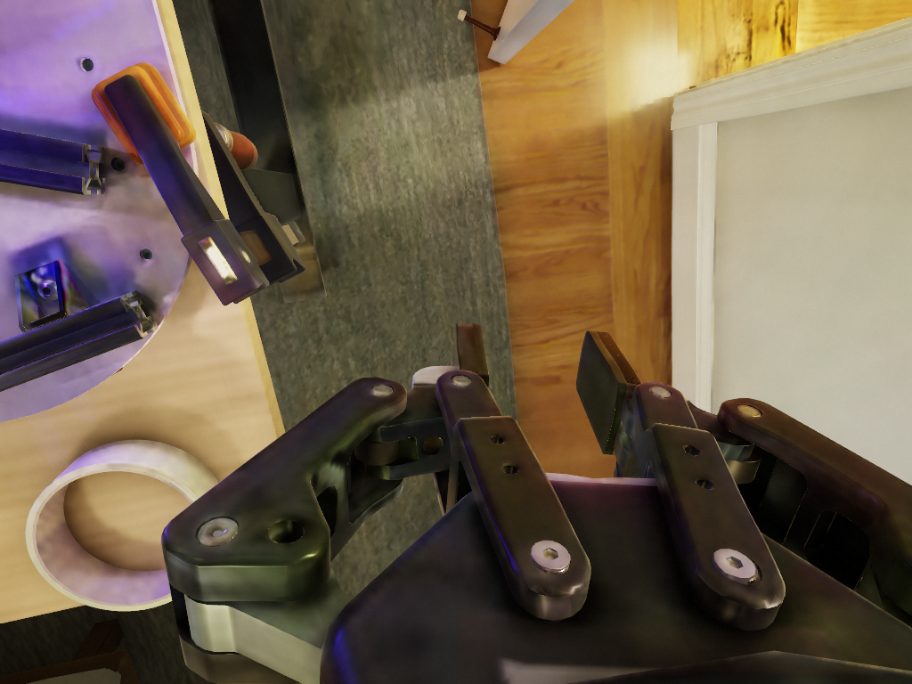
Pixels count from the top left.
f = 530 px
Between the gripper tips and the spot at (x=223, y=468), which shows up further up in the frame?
The gripper tips
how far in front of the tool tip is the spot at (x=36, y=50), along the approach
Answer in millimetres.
94 millimetres
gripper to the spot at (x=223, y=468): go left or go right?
Left
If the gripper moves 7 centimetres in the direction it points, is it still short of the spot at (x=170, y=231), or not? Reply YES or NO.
YES
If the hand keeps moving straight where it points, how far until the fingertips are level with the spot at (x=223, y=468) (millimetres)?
83 millimetres
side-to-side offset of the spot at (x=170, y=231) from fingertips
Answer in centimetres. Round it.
Left 15 centimetres
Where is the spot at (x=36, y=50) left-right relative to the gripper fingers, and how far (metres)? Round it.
Left 0.19 metres
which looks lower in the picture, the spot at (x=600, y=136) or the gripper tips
The gripper tips
